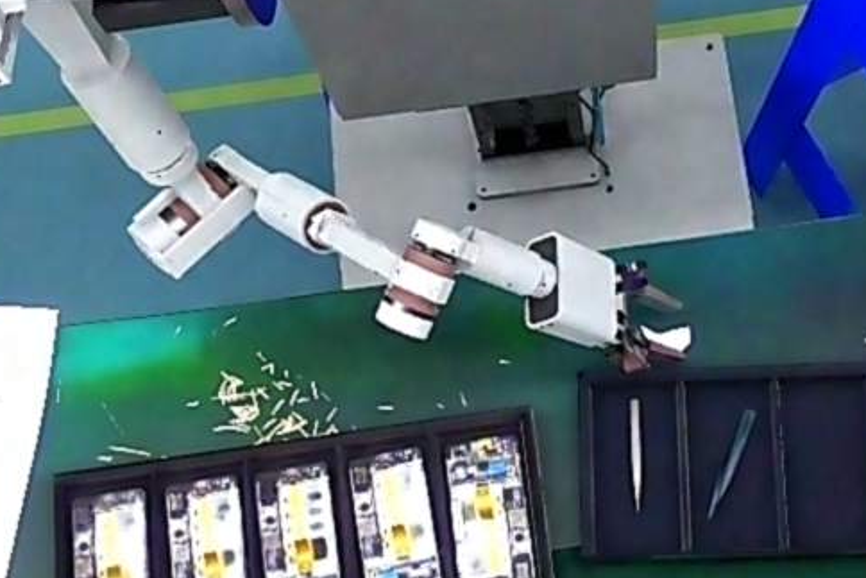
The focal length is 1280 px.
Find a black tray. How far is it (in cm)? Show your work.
Position in the image: (854, 485)
Endpoints: (826, 363), (831, 554)
Apparent size = √((831 - 826)² + (554 - 363)²) = 191 px
True size ≈ 19.1 cm
Depth = focal length × true size / apparent size = 1280 × 19.1 / 191 = 128.0 cm
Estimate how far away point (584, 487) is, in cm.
126.3
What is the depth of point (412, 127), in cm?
177.7
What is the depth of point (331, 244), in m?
1.149
